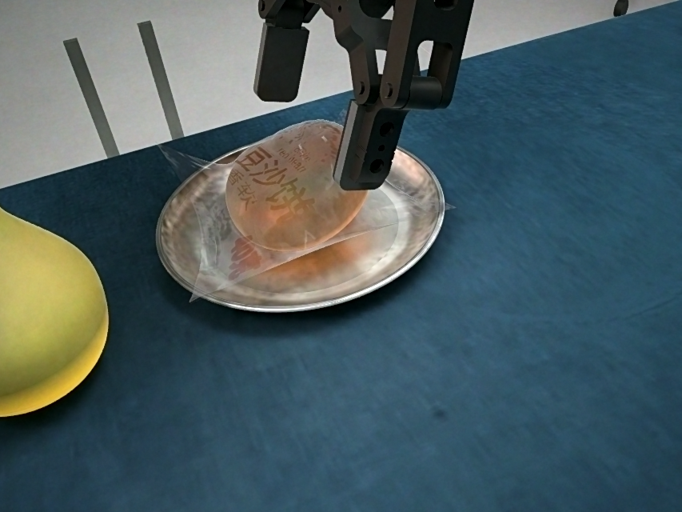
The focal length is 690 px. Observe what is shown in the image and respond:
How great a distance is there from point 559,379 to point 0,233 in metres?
0.209

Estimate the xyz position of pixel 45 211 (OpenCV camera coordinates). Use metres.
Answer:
(-0.160, -0.024, 0.376)

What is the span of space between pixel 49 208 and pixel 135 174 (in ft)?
0.162

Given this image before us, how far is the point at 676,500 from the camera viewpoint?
0.217 m

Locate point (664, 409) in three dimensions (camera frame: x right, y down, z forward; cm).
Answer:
(11.6, 5.5, 24.2)

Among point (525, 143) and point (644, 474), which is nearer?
point (644, 474)

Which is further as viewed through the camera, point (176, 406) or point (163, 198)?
point (163, 198)

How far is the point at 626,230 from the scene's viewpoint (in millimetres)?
316

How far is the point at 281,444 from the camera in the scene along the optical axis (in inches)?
9.78

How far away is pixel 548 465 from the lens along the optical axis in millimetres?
231

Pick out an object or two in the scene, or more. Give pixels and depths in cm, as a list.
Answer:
- wrapped pastry [280, 200]: 30.1 cm

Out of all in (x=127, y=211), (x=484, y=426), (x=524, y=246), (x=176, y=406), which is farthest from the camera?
(x=127, y=211)

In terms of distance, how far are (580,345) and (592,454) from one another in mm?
50

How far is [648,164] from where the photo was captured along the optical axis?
0.353 m

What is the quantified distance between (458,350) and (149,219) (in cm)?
18.0

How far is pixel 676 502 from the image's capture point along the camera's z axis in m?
0.216

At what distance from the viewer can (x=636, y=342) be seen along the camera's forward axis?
0.874 ft

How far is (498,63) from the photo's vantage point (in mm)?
455
